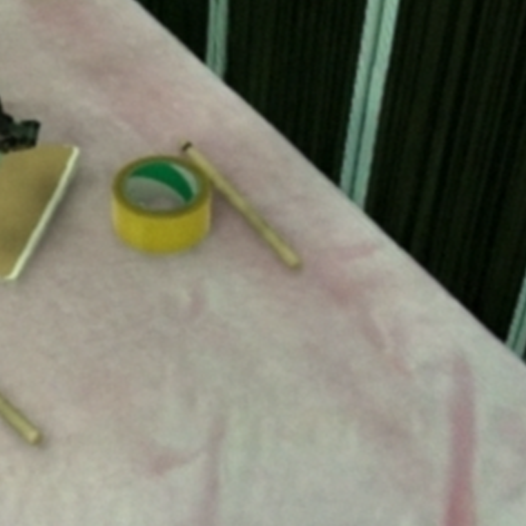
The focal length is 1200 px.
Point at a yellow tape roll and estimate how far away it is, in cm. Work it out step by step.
Location: (148, 228)
Opposite edges: (113, 205), (209, 205)
Size in pixels = 209 − 113 = 96 px
Real size ≈ 9.8 cm
Depth = focal length × real size / size in pixels = 1200 × 9.8 / 96 = 122.5 cm
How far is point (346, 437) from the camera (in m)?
1.049
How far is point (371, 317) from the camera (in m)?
1.164
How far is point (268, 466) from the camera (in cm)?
102.2
